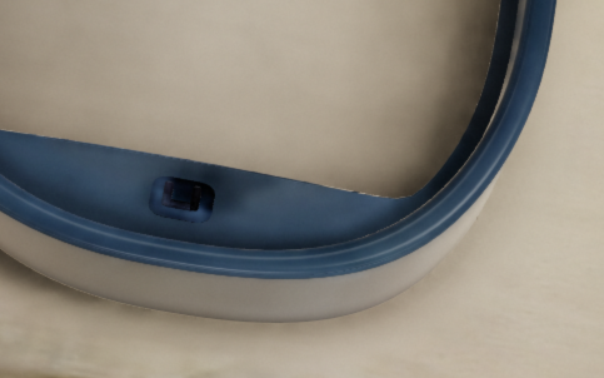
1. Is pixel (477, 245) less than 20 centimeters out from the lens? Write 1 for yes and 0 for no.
0
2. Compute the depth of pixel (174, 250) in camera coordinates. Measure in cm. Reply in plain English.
Maybe 33.7 centimeters.
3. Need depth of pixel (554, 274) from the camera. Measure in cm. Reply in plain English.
I'd say 38.4 centimeters.
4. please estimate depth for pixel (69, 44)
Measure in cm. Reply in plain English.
Pixel (69, 44) sits about 39.2 centimeters away.
